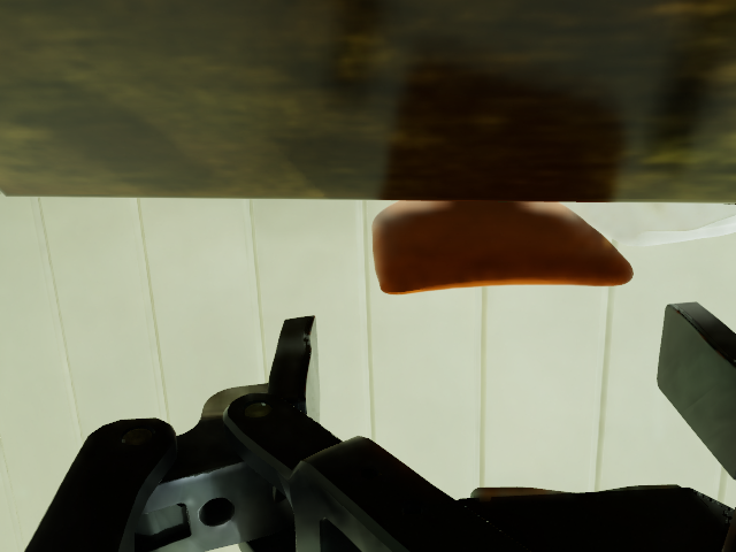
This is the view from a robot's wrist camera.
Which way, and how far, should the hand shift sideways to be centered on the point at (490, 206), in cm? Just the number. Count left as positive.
-0.5

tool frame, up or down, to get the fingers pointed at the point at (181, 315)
down

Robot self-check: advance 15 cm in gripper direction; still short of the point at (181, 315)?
yes

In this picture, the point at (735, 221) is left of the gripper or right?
right

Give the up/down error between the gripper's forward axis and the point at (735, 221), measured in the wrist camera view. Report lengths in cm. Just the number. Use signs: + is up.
1.1

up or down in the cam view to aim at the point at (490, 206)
up

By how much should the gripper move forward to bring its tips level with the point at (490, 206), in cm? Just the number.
2.4

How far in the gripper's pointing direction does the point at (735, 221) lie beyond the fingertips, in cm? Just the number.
5.3

